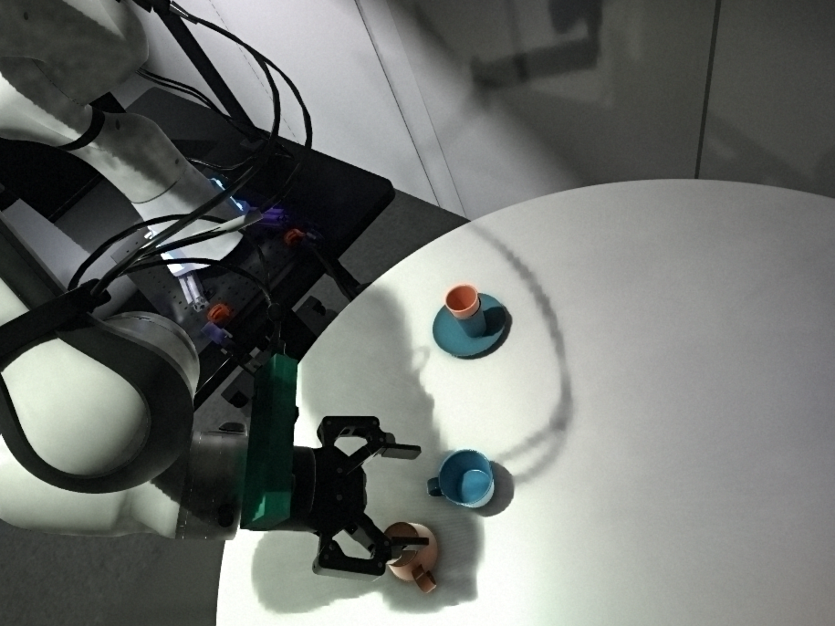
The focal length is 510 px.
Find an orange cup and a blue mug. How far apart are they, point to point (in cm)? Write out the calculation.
Orange cup: at (458, 304), depth ≈ 64.4 cm
Blue mug: at (461, 472), depth ≈ 57.0 cm
Offset across the image ≈ 19.3 cm
Depth offset = 64.4 - 57.0 = 7.4 cm
Total distance = √(offset across the image² + depth offset²) = √(19.3² + 7.4²) = 20.7 cm
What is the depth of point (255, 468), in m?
0.377
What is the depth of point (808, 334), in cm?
52.6
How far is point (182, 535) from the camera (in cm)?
40.4
